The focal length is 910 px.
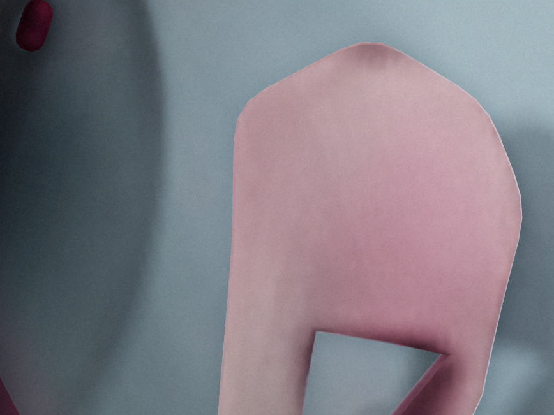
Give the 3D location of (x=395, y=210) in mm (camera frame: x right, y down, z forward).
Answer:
(13, 0, 102)

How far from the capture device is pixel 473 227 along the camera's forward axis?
10.3 cm

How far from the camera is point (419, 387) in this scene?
105 mm

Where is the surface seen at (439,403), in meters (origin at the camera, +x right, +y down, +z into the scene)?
(0.019, 0.023, 0.104)

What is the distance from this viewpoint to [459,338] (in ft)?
0.34

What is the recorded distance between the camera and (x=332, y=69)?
0.10 meters

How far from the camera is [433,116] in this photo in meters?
0.10

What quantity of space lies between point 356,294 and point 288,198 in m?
0.01

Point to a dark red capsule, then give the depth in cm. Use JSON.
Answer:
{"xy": [33, 15], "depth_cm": 16.7}

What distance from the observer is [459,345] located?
10.3 centimetres

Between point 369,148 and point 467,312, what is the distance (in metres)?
0.02

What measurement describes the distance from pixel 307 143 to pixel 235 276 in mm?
17

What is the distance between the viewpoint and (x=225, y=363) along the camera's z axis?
10.3 cm

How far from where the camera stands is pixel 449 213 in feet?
0.34
